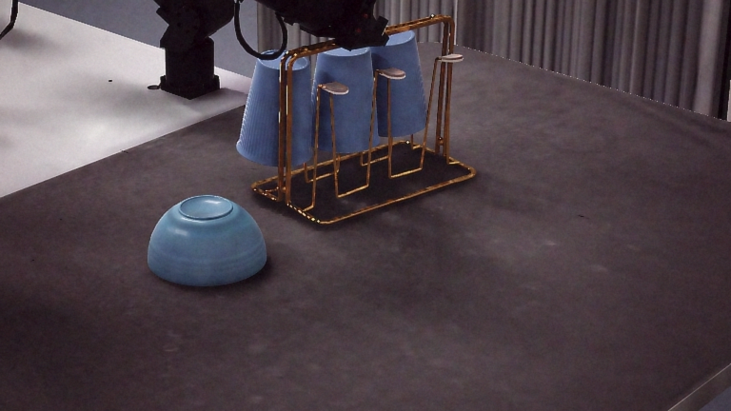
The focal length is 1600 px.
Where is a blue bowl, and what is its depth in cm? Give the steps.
Location: (209, 243)
Edges: (150, 240), (264, 240)
Apparent size = 264 − 150 = 114 px
True size ≈ 11.3 cm
Depth = focal length × true size / apparent size = 1600 × 11.3 / 114 = 158.6 cm
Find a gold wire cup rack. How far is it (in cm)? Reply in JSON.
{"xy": [339, 88], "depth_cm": 163.7}
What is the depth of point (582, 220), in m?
1.71
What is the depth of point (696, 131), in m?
1.94
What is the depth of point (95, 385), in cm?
139.1
